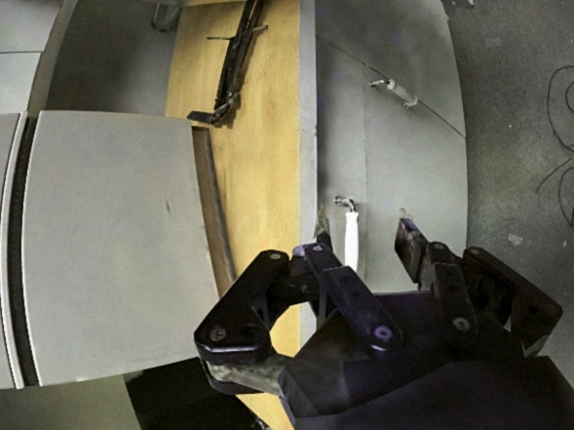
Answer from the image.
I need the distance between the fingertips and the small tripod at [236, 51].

Looks like 366 millimeters.

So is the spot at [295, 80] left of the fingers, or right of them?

Left, I think.

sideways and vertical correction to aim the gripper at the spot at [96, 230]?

Adjust 298 millimeters to the left and 54 millimeters down.

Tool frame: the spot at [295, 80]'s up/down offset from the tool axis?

Jog 101 millimeters up.

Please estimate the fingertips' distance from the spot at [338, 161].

I estimate 230 millimeters.

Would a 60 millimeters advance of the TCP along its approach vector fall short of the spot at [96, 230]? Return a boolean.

true

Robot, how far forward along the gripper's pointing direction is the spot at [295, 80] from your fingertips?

Still 195 millimeters.

